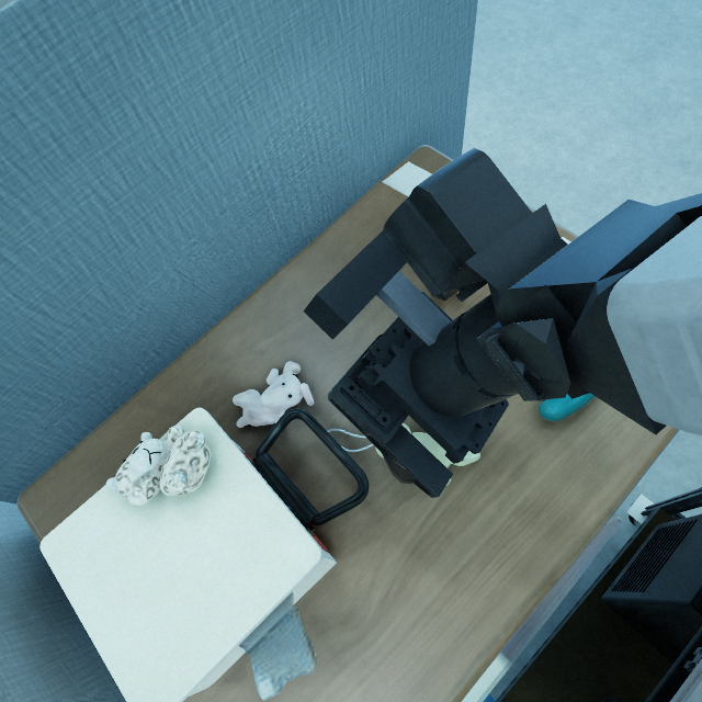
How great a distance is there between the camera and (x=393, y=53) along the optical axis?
1.610 ft

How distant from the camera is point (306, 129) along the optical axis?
472 mm

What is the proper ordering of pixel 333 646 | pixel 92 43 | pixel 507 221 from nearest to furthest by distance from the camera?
pixel 507 221 → pixel 92 43 → pixel 333 646

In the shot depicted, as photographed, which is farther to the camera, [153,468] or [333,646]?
[333,646]

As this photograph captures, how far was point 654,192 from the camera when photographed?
1.333 m

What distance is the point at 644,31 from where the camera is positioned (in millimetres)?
1585

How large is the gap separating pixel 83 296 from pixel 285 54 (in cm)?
25.1

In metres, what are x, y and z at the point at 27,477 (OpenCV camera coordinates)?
(-0.314, 0.123, 0.497)

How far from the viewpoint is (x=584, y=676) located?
2.568ft

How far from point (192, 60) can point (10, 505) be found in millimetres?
490

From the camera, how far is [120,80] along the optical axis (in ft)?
1.067

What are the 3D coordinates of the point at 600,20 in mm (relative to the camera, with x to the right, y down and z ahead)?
(796, -1055, 1629)

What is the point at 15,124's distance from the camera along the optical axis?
0.980 ft

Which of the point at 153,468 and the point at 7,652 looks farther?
the point at 7,652

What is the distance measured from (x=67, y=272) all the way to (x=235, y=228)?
0.511ft

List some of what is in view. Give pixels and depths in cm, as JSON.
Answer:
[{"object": "leopard spotted plush toy", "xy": [162, 463], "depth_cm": 36.0}, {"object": "drawer handle", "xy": [270, 467], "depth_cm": 41.5}, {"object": "drawer box", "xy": [172, 596], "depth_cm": 33.8}]

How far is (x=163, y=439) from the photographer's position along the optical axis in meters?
0.385

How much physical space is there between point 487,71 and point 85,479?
1633mm
